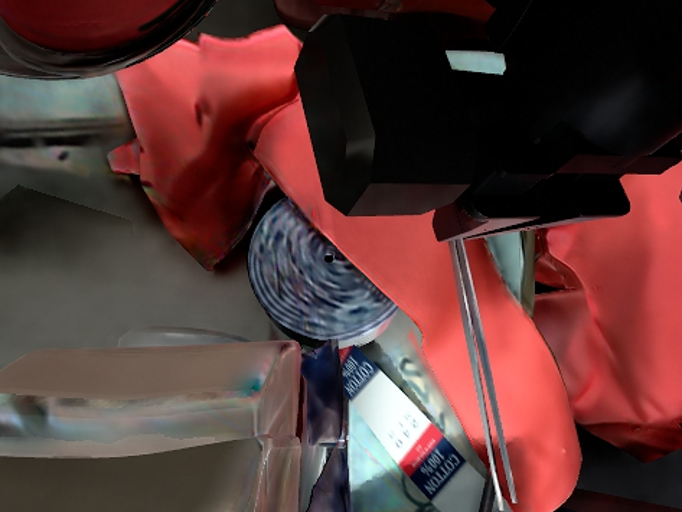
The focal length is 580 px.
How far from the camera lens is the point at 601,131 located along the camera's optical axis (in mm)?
174

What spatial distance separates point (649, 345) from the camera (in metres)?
0.578

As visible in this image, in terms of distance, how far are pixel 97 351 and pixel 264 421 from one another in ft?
0.220

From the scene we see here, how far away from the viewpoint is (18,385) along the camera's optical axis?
0.171 m

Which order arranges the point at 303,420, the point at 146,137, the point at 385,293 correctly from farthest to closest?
1. the point at 146,137
2. the point at 385,293
3. the point at 303,420

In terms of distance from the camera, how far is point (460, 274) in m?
0.266

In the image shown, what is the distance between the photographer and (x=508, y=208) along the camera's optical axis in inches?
8.01

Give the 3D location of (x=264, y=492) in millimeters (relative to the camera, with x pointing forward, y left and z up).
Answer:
(165, 22, -67)

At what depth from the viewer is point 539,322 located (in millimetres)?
774

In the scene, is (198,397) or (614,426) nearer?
(198,397)

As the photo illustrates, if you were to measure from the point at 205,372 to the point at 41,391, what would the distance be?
4.7cm

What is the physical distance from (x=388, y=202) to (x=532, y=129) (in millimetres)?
56

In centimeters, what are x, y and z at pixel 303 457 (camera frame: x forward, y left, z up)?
(22.9, 1.5, -7.9)

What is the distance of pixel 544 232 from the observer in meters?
0.747

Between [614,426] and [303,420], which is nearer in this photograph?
[303,420]

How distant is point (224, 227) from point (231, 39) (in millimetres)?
134

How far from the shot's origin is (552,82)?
0.175 m
